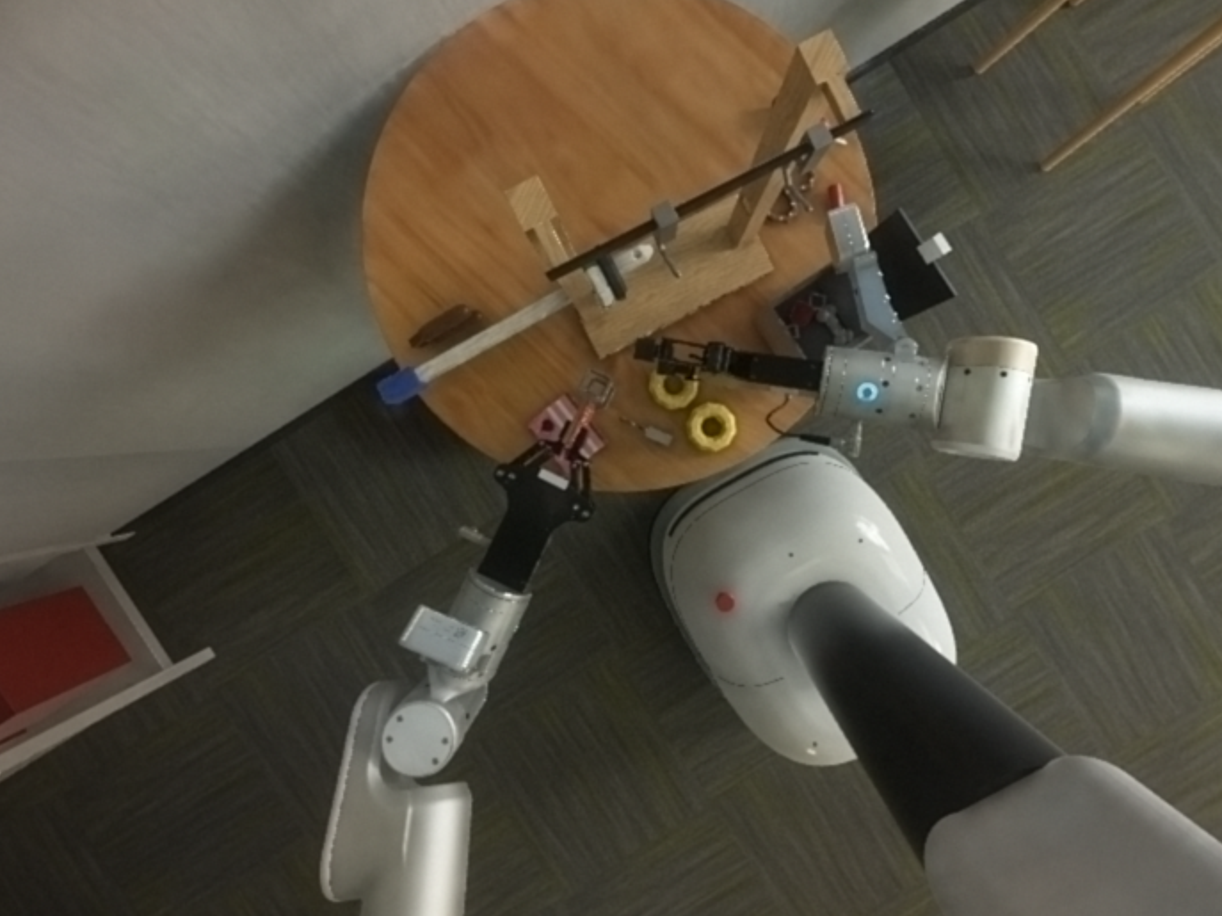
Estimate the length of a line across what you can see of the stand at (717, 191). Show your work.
True span ≈ 21.2 cm
Edges: (548, 277), (873, 114)
Apparent span = √((873 − 548)² + (277 − 114)²) = 364 px
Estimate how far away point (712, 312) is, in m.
0.562
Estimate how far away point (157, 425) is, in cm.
94.0
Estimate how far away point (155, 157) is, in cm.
49.8
